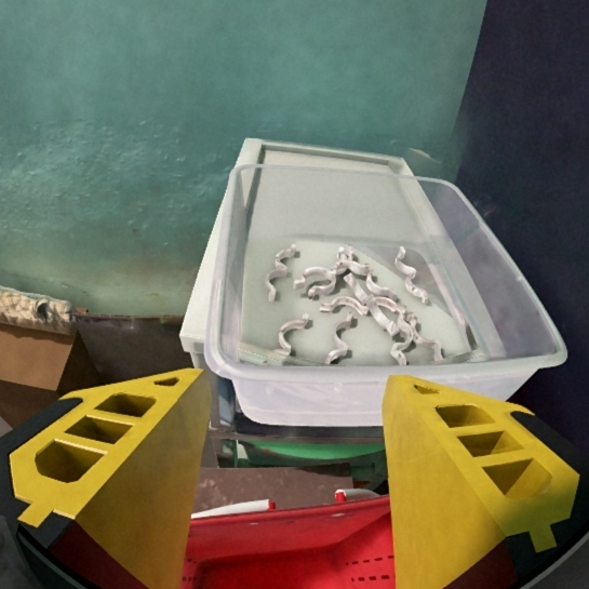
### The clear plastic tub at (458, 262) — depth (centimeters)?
32.8

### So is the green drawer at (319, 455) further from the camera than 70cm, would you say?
no

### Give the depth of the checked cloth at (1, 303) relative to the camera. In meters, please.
0.696

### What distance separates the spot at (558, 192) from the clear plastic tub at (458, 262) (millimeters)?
154

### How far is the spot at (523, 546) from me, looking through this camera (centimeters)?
3.2

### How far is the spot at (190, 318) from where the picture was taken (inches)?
10.8

